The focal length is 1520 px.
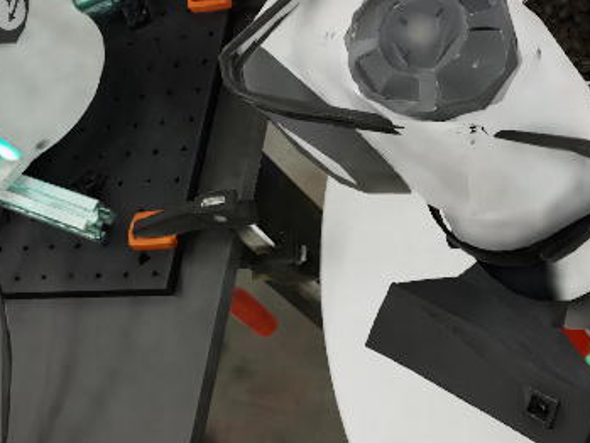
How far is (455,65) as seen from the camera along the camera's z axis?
610 millimetres

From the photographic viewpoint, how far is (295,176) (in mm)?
2110

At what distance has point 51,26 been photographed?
1.116 m

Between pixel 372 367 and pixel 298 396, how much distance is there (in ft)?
2.966

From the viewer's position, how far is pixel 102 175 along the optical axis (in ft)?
3.769

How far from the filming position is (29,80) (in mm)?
1104

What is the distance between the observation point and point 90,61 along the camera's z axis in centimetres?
114.3

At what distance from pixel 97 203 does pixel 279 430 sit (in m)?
0.884

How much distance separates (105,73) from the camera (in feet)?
3.932

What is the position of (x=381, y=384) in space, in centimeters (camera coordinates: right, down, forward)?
(5.8, 11.1, 104.2)

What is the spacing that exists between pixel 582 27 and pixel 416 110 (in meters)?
0.507

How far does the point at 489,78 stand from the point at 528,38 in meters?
0.025

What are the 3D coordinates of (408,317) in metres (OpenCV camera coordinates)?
(0.056, 0.048, 0.769)

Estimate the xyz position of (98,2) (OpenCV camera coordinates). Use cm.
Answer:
(-15.8, -17.7, 121.4)

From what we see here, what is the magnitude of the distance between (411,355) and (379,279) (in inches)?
12.49

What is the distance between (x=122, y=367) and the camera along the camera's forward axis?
3.520 ft

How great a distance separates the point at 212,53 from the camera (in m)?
1.154
